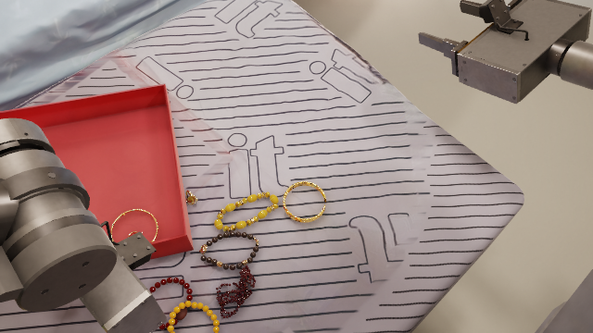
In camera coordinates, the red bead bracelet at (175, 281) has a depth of 69.9cm.
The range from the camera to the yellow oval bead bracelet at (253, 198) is 75.7cm.
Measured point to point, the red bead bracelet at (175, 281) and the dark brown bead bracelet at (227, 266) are 6.7cm apart.
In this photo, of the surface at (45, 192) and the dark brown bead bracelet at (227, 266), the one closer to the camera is the surface at (45, 192).
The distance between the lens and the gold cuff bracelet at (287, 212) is 74.4cm.
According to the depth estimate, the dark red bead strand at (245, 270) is 70.0cm from the camera.
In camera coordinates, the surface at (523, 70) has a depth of 63.2cm.
